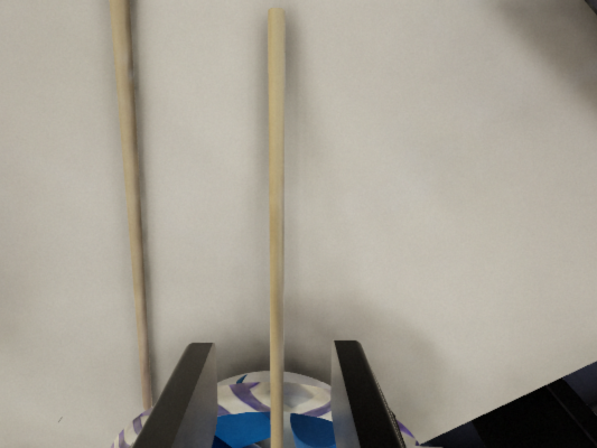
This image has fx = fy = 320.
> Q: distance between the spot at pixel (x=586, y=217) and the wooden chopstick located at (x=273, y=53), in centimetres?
It comes to 13.8 cm.
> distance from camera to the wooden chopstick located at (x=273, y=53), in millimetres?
Maybe 96 mm.
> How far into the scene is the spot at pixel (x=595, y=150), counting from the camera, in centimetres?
12.2 cm, roughly.
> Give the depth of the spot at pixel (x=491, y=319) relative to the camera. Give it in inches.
Looks like 6.1 in.
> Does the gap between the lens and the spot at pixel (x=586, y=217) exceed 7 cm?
Yes.
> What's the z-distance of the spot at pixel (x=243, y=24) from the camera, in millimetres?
About 100 mm.
